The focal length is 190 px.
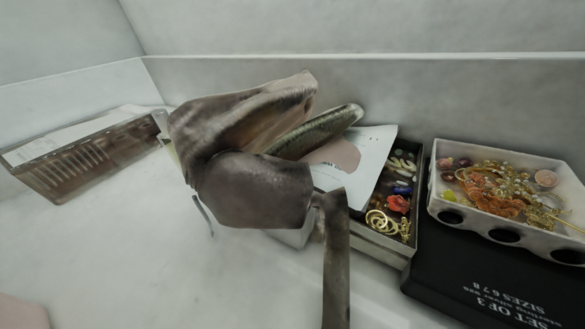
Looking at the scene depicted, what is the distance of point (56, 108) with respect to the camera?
34.4 centimetres

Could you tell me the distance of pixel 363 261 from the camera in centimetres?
19.1

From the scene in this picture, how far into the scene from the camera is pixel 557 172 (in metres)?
0.184

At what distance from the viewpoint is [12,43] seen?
301 millimetres

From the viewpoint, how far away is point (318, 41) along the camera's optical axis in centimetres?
26.0

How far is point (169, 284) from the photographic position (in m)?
0.191

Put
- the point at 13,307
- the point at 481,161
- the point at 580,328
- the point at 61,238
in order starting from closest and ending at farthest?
the point at 580,328, the point at 13,307, the point at 481,161, the point at 61,238

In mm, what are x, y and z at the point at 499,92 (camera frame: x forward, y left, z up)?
(187, -206, 72)

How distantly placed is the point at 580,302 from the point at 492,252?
45 mm

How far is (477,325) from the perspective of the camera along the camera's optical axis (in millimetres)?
141

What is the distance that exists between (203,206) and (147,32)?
41.9 cm

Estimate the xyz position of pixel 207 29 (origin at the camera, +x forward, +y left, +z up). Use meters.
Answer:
(0.333, 0.150, 0.239)

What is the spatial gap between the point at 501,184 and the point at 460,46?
147mm

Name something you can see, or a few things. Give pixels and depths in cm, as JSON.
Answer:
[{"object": "pink bead", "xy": [550, 180], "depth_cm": 17.9}, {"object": "cloth bag", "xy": [231, 176], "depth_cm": 13.2}, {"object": "brownish plastic box", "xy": [77, 165], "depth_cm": 29.5}, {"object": "gold hoop earrings", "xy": [386, 231], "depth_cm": 16.7}]

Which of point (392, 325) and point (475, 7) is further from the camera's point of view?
point (475, 7)

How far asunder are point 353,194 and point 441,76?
16.1cm

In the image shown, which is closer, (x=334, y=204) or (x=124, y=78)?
(x=334, y=204)

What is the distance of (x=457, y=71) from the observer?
0.633 ft
